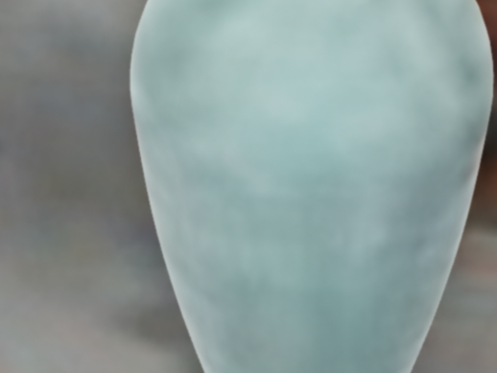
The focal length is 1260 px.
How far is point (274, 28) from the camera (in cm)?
9.3
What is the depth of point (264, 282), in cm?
10.2
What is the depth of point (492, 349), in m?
0.156
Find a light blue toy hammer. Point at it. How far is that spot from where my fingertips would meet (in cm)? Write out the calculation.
Where the fingertips would meet: at (261, 91), depth ≈ 11.5 cm
Light blue toy hammer: at (268, 59), depth ≈ 9.3 cm
Forward = object depth − fingertip depth = 9.3 − 11.5 = -2.2 cm
Right of the fingertips ≈ 0.2 cm
Down from the fingertips ≈ -0.3 cm
Straight-line distance = √(forward² + right² + down²) = √((-2.2)² + 0.2² + (-0.3)²) = 2.2 cm
